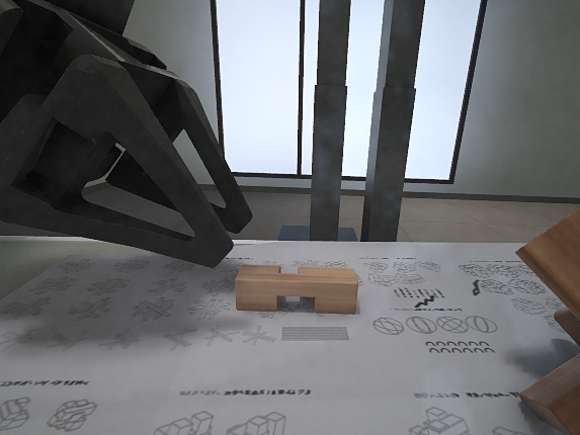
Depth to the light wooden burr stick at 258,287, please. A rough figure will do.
Approximately 6 inches.
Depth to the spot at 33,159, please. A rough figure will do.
Approximately 5 inches.
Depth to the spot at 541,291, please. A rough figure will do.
Approximately 7 inches.
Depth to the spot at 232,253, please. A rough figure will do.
Approximately 9 inches.
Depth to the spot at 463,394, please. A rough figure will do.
Approximately 4 inches.
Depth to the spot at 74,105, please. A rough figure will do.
Approximately 4 inches.
